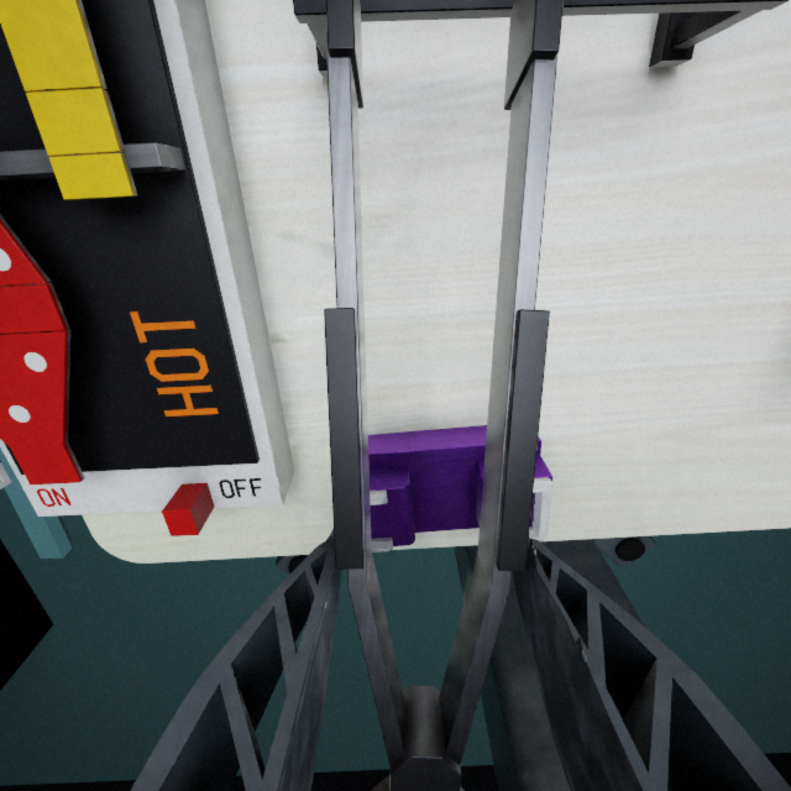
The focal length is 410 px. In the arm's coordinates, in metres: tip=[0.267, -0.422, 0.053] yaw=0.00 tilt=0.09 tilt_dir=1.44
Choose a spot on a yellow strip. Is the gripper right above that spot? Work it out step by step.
Yellow strip: at (32, 35)
Where the gripper would land: (408, 351)
Error right in the image ≈ -0.096 m
Error up in the image ≈ 0.100 m
Image right, in the arm's axes = (cos(yaw), sin(yaw)) = (cos(0.00), sin(0.00)) = (1.000, 0.000)
Image up, in the arm's axes = (-sin(yaw), cos(yaw)) = (0.000, 1.000)
Move = error right × image right + error up × image up = -0.096 × (1.000, 0.000) + 0.100 × (0.000, 1.000) = (-0.096, 0.100) m
Goal = tip + move = (0.267, -0.422) + (-0.096, 0.100) = (0.171, -0.322) m
Distance to move = √((-0.096)² + 0.100²) = 0.139 m
Lined up (within 0.02 m)? 0.139 ≥ 0.02, so no
